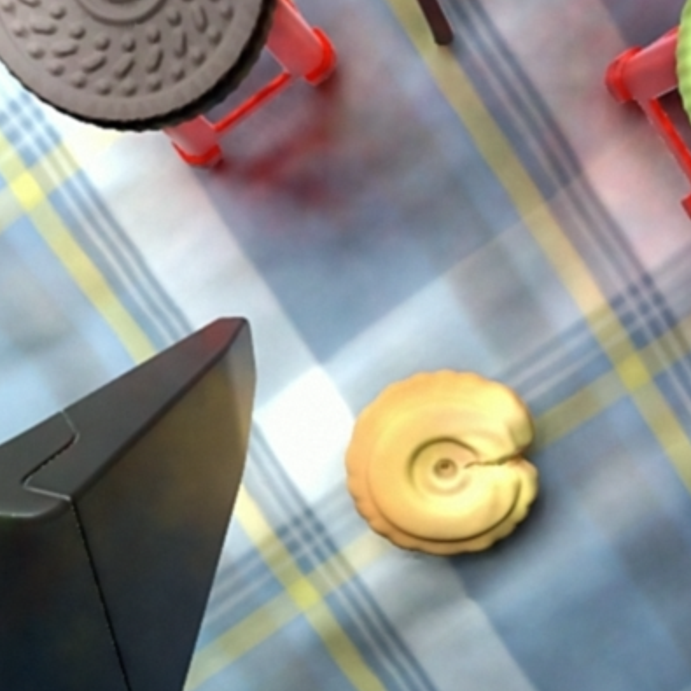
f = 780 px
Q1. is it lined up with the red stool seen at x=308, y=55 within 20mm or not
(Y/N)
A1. N

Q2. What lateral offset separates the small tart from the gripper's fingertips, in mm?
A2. 1mm to the left

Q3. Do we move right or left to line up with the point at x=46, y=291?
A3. left

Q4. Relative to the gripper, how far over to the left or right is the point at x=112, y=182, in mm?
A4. 71mm to the left

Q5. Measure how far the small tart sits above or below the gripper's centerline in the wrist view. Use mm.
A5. 46mm down

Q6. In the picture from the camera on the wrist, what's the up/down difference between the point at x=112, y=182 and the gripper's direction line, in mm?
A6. 2mm up

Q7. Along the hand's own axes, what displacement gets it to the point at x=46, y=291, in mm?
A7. 87mm to the left, 20mm down, 58mm forward

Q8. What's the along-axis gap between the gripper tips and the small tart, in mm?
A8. 39mm

